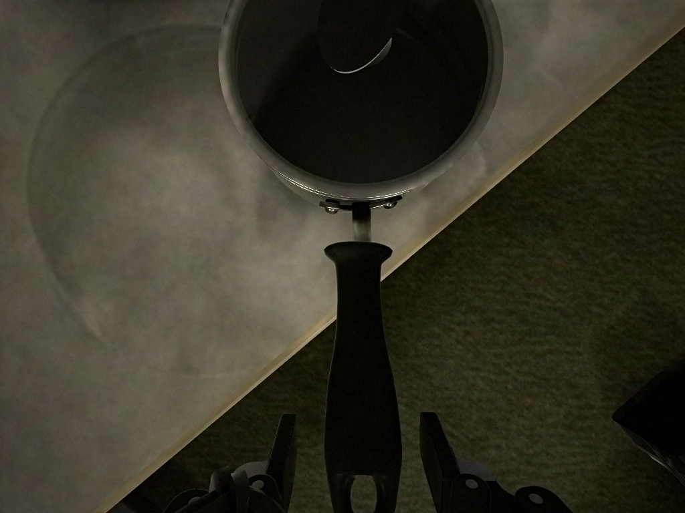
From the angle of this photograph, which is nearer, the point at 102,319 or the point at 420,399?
the point at 102,319

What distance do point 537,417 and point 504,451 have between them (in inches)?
3.63

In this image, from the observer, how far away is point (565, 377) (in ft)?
2.32

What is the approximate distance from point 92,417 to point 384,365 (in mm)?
229

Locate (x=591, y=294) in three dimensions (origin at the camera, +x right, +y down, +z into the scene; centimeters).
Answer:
(48.4, 7.5, 71.0)

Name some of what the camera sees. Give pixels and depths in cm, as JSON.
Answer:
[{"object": "small black saucepan", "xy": [372, 405], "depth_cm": 16.2}]

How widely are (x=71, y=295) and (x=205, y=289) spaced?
0.10 meters

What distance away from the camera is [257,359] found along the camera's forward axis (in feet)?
0.86

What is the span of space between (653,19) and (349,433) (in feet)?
1.16

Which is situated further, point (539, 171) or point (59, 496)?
point (539, 171)

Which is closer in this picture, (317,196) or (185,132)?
(317,196)

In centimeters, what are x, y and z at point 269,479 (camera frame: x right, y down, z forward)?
(-2.4, 7.5, 12.2)

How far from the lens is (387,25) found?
0.492 feet

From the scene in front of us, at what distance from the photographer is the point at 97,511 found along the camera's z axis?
0.858 ft

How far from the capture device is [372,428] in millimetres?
159

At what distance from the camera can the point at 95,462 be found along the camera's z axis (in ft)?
0.86

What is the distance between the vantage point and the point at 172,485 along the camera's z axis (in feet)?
2.32

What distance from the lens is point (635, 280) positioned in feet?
2.33
